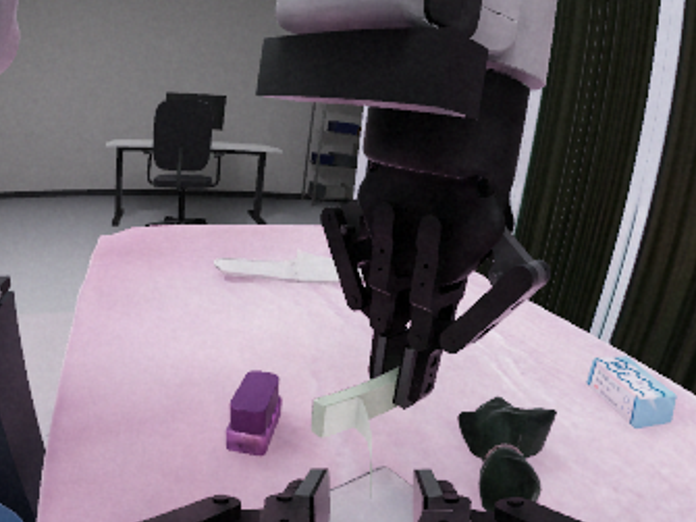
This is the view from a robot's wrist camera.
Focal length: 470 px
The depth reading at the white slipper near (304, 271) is 75.4 cm.
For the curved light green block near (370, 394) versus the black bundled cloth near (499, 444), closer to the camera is the curved light green block.
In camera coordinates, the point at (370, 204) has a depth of 24.1 cm.
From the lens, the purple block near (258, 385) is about 35.7 cm away.
